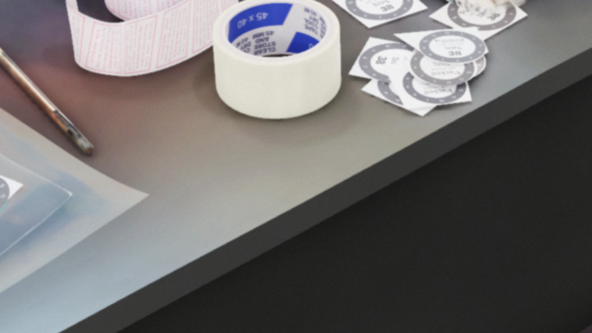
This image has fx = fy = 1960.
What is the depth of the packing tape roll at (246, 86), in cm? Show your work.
True span: about 9.0 cm
Opposite edges: (213, 58), (340, 54)
Span in the image = sqrt((340 - 213)^2 + (58 - 54)^2) = 127 px
Depth = focal length * true span / span in the image = 1960 * 9.0 / 127 = 138.9 cm
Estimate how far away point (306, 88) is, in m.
1.39
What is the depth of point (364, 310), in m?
1.49
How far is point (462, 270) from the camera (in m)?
1.54
